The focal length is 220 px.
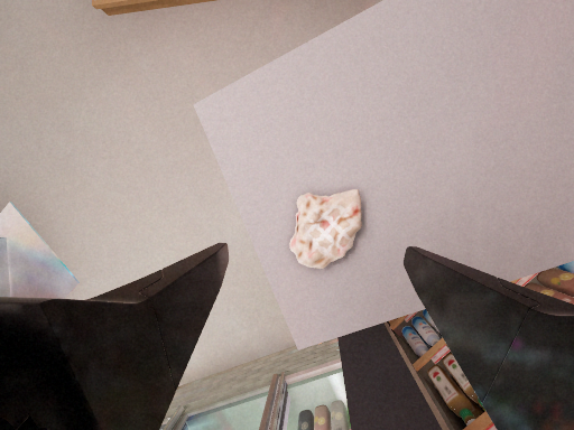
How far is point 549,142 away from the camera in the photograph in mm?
268

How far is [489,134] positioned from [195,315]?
0.376m

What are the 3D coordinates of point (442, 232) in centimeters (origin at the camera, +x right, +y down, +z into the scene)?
(20.6, 2.3, 29.1)

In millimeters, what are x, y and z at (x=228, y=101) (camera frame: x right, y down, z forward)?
(-86, -167, 321)

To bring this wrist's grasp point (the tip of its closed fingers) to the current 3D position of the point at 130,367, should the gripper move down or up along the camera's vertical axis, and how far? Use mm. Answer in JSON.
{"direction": "down", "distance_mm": 17}

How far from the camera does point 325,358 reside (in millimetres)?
1249

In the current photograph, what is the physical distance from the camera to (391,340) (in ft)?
1.799

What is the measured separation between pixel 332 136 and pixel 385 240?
0.161 meters

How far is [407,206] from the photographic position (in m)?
0.295

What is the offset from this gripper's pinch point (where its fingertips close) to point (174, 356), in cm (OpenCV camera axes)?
(-4.9, 2.5, -4.0)

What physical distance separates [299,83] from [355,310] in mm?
330

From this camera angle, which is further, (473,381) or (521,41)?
(521,41)

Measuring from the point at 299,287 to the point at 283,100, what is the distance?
27.0 centimetres

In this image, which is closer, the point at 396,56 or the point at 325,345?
the point at 396,56

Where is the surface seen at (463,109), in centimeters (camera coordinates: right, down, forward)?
(22.5, -13.5, 27.9)

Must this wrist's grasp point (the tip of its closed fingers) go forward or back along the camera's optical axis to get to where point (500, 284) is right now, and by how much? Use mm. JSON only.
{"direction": "back", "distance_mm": 42}

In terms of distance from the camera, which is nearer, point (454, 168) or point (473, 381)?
point (473, 381)

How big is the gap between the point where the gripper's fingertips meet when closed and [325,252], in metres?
0.188

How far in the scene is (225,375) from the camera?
1531mm

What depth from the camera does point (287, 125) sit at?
0.311 m

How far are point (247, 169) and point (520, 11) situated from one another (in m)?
0.389

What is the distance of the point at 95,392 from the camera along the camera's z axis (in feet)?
0.145

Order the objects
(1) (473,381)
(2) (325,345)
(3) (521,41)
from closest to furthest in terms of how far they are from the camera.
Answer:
(1) (473,381) → (3) (521,41) → (2) (325,345)

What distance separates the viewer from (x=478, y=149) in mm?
280

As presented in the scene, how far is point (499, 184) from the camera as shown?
0.278 metres

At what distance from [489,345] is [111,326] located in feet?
0.329

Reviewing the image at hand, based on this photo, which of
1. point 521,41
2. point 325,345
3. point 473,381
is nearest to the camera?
point 473,381
